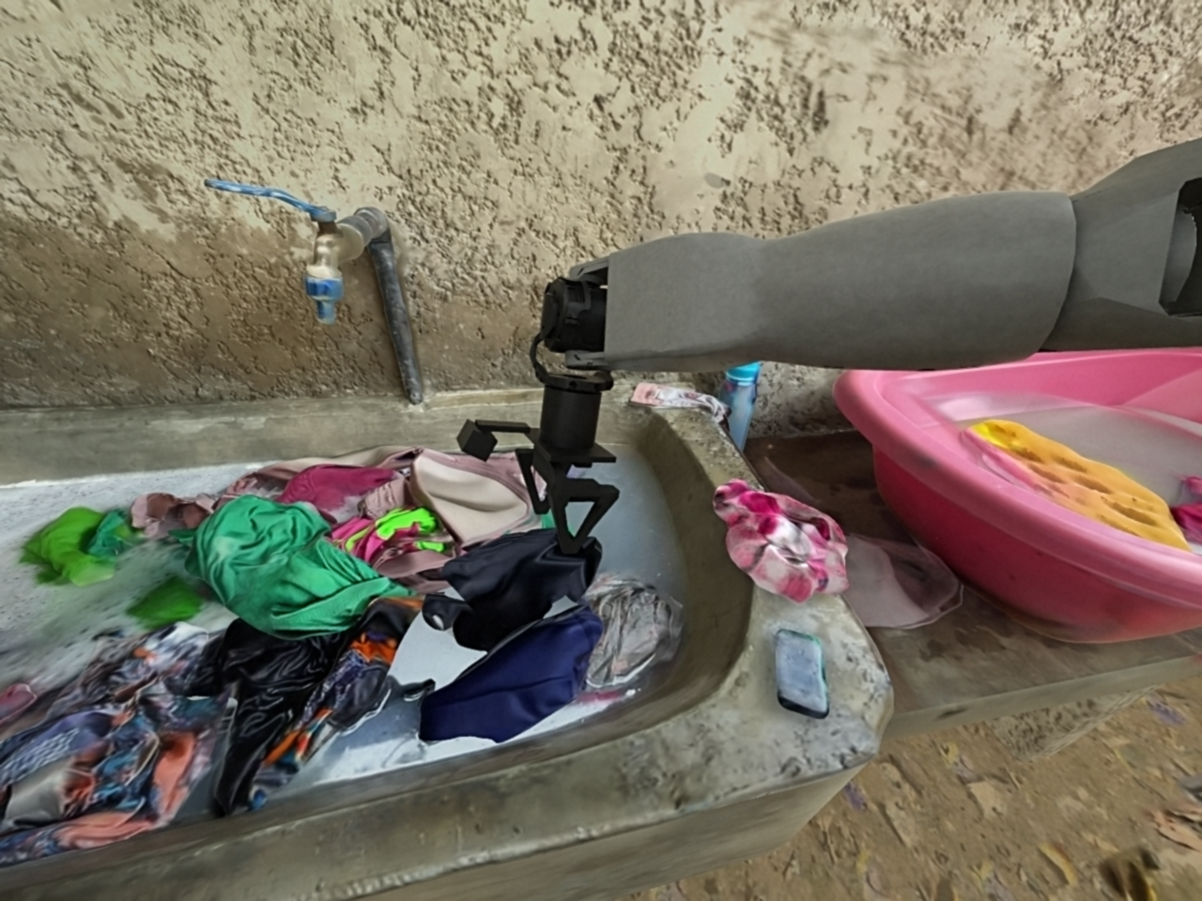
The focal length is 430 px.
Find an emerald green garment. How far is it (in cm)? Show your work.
Pixel: (297, 562)
Edges: (241, 617), (333, 516)
Size in the image = √((333 − 241)² + (617 − 516)²) = 137 px
True size ≈ 14.0 cm
Depth = focal length × true size ÷ size in the image = 430 × 14.0 ÷ 137 = 43.9 cm
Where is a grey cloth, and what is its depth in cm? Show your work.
Pixel: (634, 618)
Edges: (623, 583), (629, 684)
Size in the image = √((629 − 623)² + (684 − 583)²) = 101 px
True size ≈ 10.3 cm
Depth = focal length × true size ÷ size in the image = 430 × 10.3 ÷ 101 = 43.9 cm
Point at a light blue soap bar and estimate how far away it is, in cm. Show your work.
Pixel: (799, 684)
Edges: (801, 632), (803, 715)
Size in the image = √((803 − 801)² + (715 − 632)²) = 83 px
True size ≈ 6.0 cm
Depth = focal length × true size ÷ size in the image = 430 × 6.0 ÷ 83 = 31.1 cm
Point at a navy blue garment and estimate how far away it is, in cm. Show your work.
Pixel: (531, 655)
Edges: (491, 649), (538, 722)
Size in the image = √((538 − 491)² + (722 − 649)²) = 87 px
True size ≈ 6.8 cm
Depth = focal length × true size ÷ size in the image = 430 × 6.8 ÷ 87 = 33.6 cm
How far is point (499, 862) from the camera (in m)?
0.239
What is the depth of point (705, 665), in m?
0.359
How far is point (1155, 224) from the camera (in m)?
0.208
